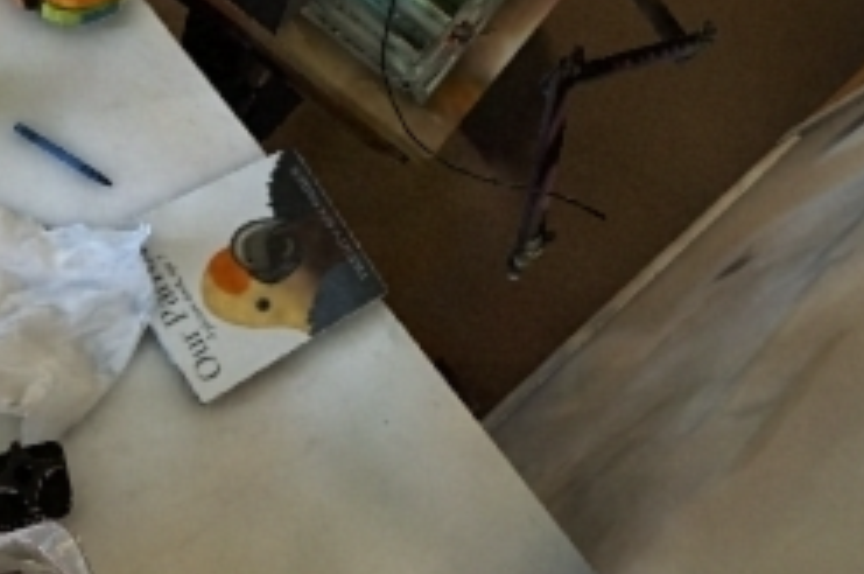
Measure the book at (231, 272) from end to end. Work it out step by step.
True size ~ 18.3 cm
Edge pixels: (146, 324), (335, 209)
Size in pixels = sqrt((335 - 146)**2 + (324 - 209)**2) = 221 px
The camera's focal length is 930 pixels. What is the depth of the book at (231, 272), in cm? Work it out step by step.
Distance from the camera = focal length * true size / size in pixels = 930 * 18.3 / 221 = 77.0 cm
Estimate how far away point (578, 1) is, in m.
2.521
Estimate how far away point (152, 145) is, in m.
0.798
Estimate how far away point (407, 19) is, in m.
1.174
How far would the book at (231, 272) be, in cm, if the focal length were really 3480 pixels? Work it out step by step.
Distance from the camera = focal length * true size / size in pixels = 3480 * 18.3 / 221 = 288.2 cm
